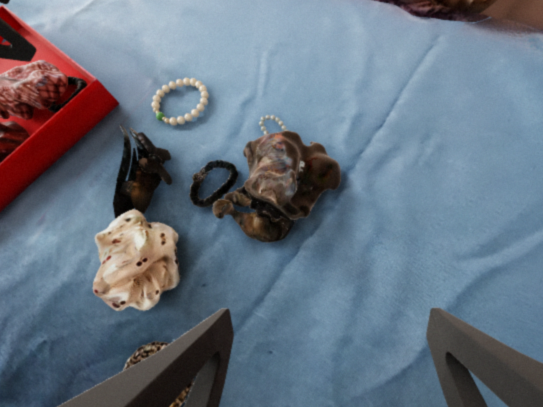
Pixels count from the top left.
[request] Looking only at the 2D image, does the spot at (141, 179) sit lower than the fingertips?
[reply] No
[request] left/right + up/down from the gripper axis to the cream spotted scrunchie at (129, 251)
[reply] Left: 0.155 meters / down: 0.035 meters
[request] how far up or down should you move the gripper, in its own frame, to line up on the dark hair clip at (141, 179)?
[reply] Up: 0.003 meters
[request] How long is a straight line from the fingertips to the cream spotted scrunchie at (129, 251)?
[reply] 0.193 meters
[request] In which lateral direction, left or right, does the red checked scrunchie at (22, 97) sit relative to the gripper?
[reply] Left
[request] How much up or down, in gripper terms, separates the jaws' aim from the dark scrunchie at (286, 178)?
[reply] Up: 0.021 meters
